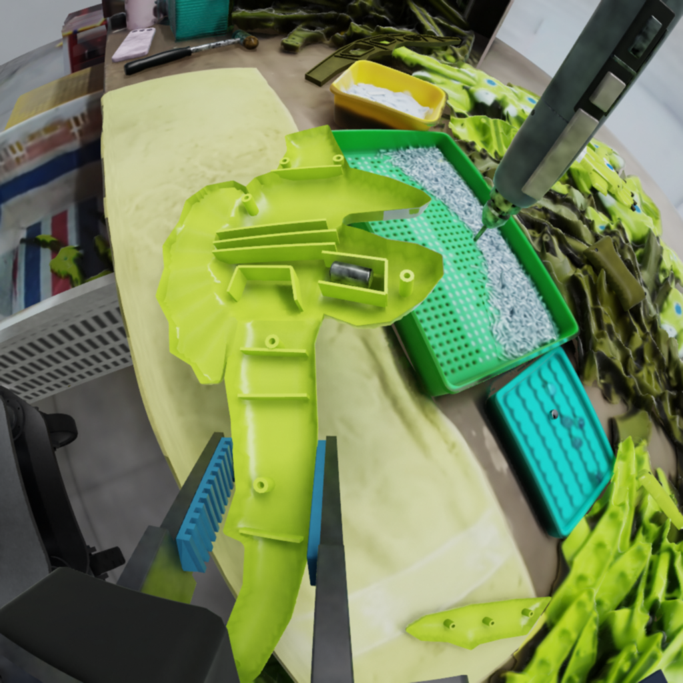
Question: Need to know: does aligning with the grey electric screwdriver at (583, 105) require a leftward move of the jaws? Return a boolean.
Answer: false

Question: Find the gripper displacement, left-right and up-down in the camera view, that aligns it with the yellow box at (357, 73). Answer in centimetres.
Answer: right 4.3 centimeters / up 26.4 centimeters

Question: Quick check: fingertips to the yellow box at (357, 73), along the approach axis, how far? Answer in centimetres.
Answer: around 33.7 centimeters

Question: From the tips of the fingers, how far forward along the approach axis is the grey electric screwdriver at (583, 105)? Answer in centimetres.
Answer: around 3.4 centimeters

